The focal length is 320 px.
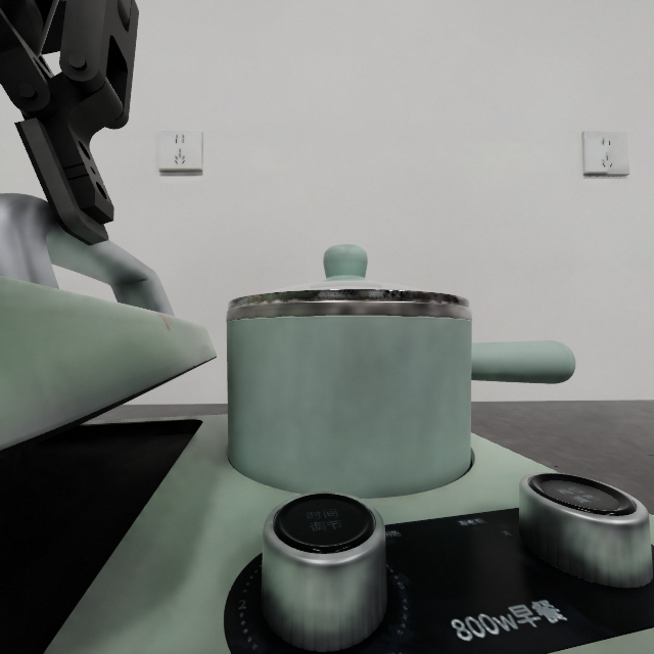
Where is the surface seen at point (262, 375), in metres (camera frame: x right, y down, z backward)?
(-0.031, 0.023, -0.152)

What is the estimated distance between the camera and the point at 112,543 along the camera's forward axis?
12.3 centimetres

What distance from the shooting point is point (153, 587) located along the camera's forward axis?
0.088 meters

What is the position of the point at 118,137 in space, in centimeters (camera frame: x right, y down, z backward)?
(-41.3, -37.5, -62.3)

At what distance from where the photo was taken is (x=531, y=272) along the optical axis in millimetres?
642

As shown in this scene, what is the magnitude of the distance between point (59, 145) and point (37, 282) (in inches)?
2.28

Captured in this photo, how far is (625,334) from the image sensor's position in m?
0.645

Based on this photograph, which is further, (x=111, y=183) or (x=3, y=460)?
(x=111, y=183)

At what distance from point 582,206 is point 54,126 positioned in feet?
2.769

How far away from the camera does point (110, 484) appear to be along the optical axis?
6.74 inches

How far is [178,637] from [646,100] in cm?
107.0

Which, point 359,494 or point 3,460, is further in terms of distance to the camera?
point 3,460

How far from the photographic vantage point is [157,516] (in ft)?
0.401

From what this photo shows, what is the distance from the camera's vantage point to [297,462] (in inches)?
5.62

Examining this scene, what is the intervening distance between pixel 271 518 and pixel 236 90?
77.9 centimetres

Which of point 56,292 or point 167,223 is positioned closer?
point 56,292

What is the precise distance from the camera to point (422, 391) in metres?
0.144
